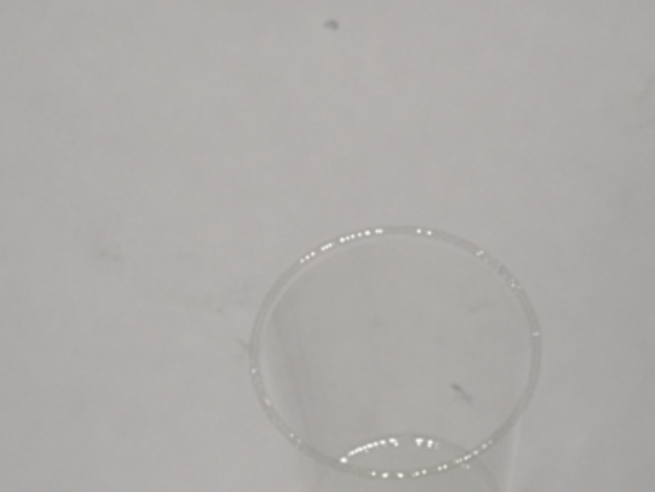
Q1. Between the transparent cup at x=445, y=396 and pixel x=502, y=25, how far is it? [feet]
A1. 0.5 feet

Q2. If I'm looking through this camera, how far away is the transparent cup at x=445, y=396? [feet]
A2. 3.8 feet

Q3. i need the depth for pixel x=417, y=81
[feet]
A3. 4.1 feet

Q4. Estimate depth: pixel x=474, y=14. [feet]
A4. 4.1 feet

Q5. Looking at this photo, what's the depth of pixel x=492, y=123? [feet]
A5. 4.0 feet

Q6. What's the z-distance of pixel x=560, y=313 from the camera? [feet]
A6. 3.9 feet

